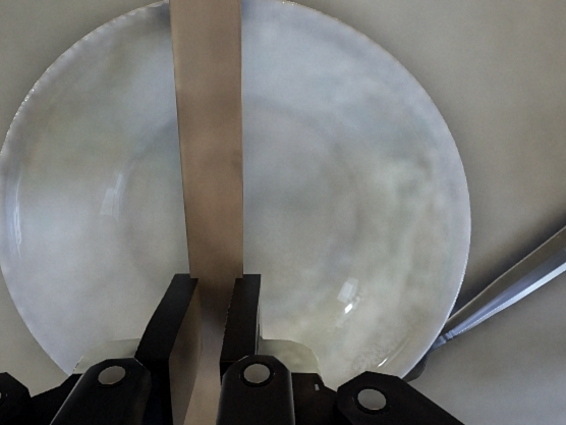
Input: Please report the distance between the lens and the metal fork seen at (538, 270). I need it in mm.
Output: 157 mm
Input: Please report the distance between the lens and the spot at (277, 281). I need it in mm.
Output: 163 mm
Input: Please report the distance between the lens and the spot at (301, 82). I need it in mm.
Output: 130 mm
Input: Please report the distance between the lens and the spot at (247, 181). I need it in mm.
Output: 151 mm
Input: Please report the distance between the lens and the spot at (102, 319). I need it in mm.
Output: 147 mm
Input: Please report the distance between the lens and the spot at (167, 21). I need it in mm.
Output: 107 mm
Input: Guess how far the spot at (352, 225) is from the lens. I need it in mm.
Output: 155 mm
